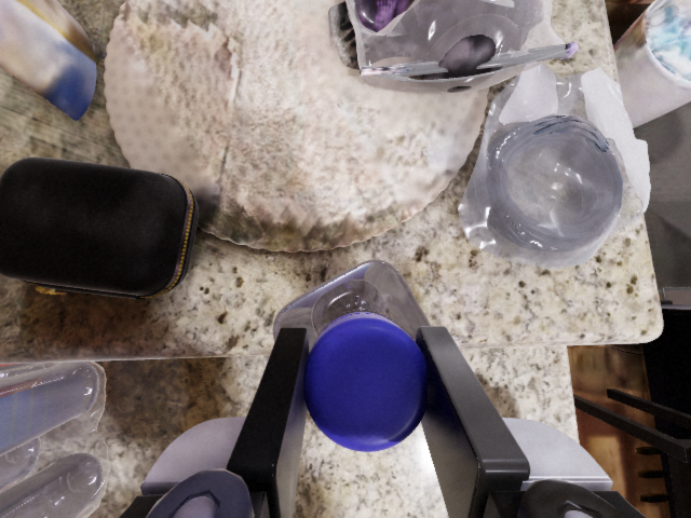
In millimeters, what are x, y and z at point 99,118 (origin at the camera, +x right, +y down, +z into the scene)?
(-243, -139, 268)

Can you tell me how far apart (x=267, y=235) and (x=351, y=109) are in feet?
0.49

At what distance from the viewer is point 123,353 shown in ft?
0.79

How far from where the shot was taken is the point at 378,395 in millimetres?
61

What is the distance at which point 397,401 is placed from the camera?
61 mm

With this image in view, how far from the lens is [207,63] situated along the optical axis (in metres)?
0.27

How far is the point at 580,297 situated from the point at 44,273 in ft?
1.44

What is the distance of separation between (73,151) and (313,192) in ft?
0.78

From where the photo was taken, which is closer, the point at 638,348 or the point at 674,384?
the point at 674,384

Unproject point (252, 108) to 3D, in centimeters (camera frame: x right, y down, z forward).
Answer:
(-9.2, -14.8, 26.7)

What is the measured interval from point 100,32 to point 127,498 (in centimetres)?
52.6

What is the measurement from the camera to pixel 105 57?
277 mm

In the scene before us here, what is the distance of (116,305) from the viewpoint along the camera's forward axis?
0.24 meters

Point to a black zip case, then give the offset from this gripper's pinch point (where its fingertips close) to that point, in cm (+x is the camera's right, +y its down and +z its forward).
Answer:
[111,232], offset (-17.0, -4.6, 11.6)

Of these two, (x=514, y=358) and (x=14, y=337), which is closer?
(x=14, y=337)

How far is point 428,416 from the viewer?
0.203 feet

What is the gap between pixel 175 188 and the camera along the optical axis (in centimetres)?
21.2

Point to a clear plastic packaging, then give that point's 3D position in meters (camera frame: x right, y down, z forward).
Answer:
(527, 199), at (0.159, -0.052, 0.237)
